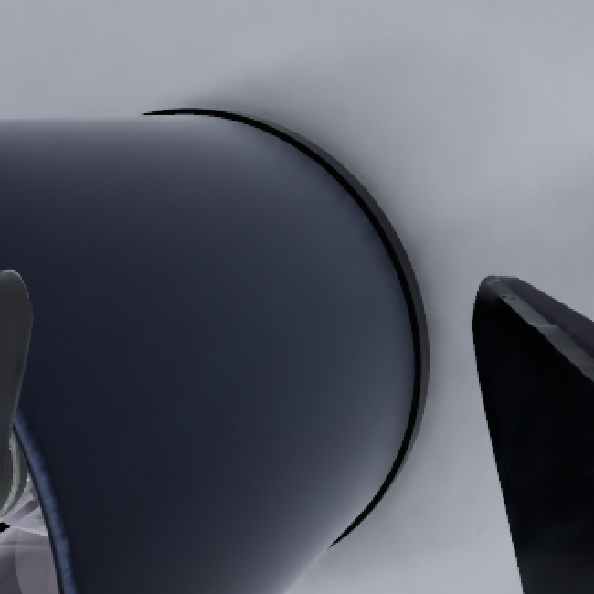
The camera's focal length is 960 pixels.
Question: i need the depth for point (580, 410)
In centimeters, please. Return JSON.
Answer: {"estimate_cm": 10}

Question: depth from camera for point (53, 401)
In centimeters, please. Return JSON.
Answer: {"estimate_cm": 21}

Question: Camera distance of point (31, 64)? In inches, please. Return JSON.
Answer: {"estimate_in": 20}

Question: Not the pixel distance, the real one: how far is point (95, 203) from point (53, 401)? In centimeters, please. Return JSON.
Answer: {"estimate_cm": 8}

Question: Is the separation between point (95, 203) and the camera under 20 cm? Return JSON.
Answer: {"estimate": false}

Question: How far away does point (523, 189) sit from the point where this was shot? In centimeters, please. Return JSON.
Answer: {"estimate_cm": 41}

